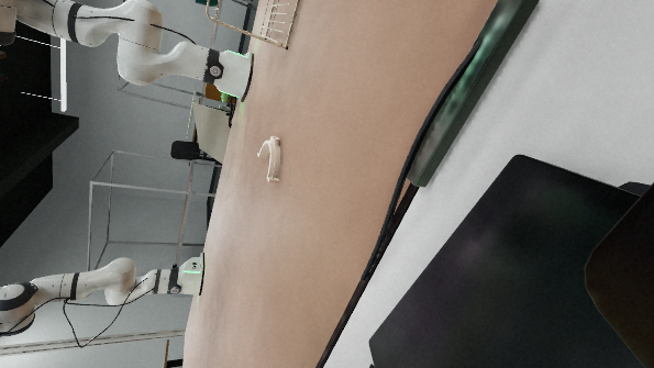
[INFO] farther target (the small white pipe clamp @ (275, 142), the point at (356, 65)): The small white pipe clamp @ (275, 142)
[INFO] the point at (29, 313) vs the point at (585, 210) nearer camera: The point at (585, 210)
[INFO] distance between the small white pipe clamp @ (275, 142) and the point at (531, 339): 544 mm
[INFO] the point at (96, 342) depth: 1743 mm
